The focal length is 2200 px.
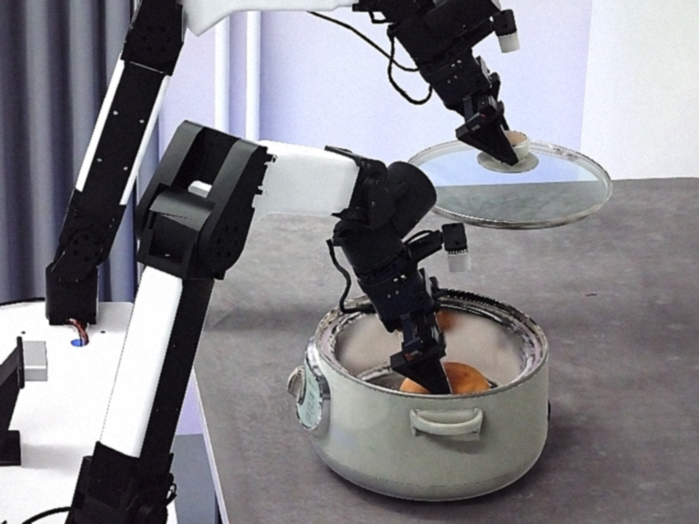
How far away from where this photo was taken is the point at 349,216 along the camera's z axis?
2.123 meters

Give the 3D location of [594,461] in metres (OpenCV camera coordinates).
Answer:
(0.257, 0.209, 2.304)

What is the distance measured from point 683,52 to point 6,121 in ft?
3.575

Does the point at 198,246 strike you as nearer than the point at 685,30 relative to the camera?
Yes

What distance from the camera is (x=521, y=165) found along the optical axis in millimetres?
2455

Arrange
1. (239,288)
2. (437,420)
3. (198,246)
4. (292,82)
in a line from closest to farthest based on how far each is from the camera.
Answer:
1. (198,246)
2. (437,420)
3. (239,288)
4. (292,82)

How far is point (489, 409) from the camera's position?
7.096 feet

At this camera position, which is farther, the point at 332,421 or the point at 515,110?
the point at 515,110

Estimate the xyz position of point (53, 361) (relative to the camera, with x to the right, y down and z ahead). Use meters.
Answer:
(-0.330, 0.111, 2.450)

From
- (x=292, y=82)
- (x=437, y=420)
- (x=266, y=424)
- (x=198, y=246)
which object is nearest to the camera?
(x=198, y=246)

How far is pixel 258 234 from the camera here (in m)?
2.783

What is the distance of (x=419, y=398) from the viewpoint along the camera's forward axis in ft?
7.038

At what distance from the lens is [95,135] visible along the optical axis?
2438mm

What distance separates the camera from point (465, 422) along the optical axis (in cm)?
212.5

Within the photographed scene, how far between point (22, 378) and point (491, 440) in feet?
1.545

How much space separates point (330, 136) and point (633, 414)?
1316 mm

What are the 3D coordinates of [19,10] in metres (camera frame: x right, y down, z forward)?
(-0.522, -0.398, 3.481)

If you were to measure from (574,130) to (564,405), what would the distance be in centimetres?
133.6

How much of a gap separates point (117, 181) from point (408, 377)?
0.455 metres

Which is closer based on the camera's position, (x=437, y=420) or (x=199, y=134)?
(x=199, y=134)

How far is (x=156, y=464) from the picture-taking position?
1.973 metres

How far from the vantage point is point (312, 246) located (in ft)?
9.043

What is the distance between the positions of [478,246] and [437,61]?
1.389 ft
